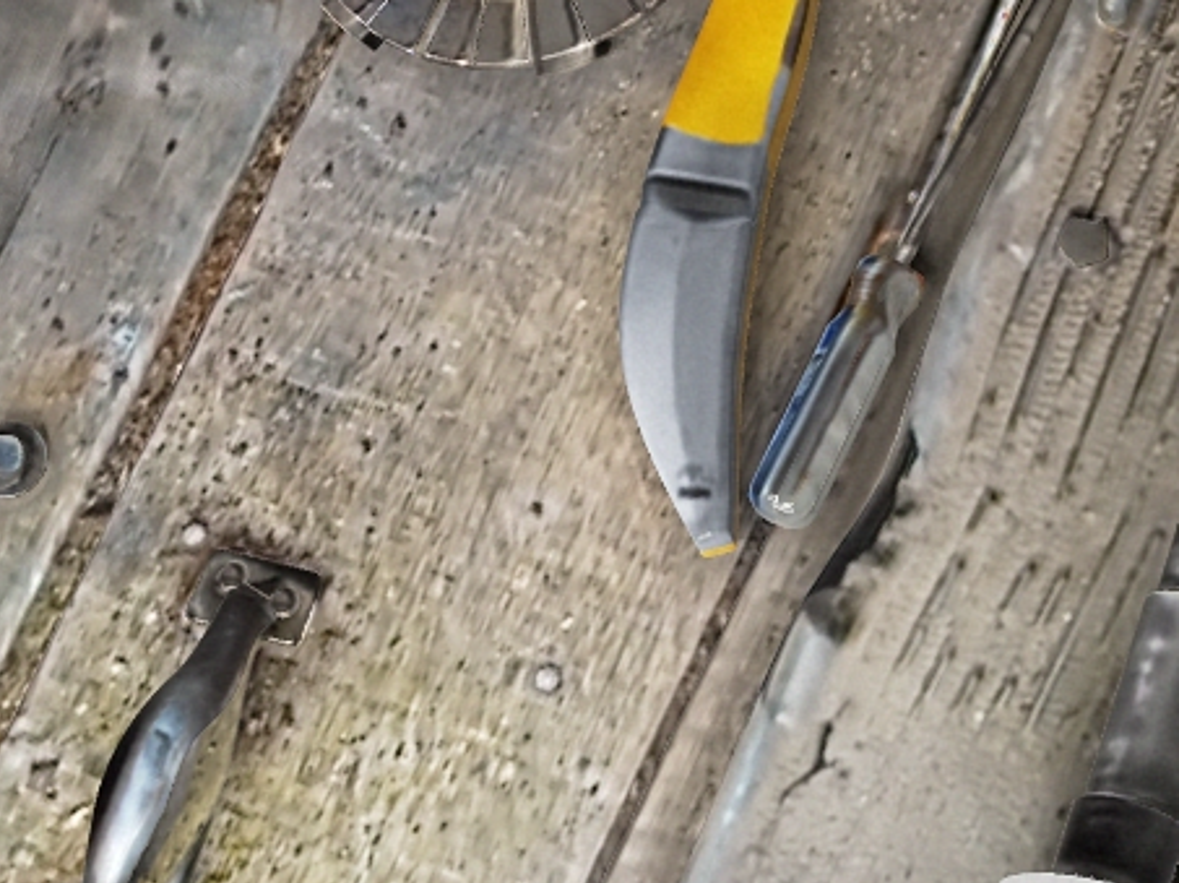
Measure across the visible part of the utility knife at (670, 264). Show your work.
Actual size: about 2.6 cm
Opposite edges: (625, 257), (754, 277)
Apparent size = sqrt((754 - 625)^2 + (277 - 257)^2) = 131 px
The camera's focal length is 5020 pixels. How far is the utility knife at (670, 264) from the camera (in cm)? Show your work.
Distance from the camera = focal length * actual size / apparent size = 5020 * 2.6 / 131 = 99.6 cm
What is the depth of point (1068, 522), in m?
0.985
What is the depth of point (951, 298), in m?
0.998
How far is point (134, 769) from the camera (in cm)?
100.7
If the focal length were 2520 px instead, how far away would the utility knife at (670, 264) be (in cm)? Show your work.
Distance from the camera = focal length * actual size / apparent size = 2520 * 2.6 / 131 = 50.0 cm
